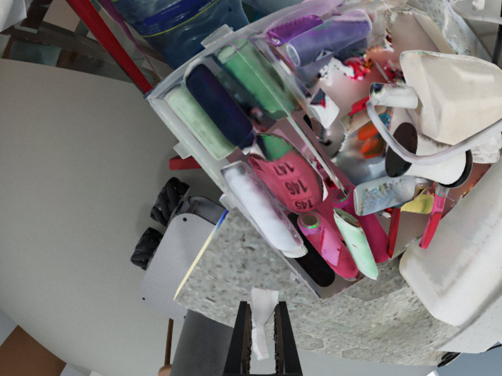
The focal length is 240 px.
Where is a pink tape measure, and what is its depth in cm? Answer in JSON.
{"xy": [308, 193], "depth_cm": 11.1}
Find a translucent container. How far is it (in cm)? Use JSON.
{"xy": [404, 184], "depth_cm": 11.2}
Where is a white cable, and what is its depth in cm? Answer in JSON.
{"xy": [372, 114], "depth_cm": 8.4}
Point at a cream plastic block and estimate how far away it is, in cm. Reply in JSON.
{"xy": [465, 90], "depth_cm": 7.4}
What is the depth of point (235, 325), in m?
0.108
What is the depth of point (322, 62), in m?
0.109
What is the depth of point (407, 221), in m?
0.147
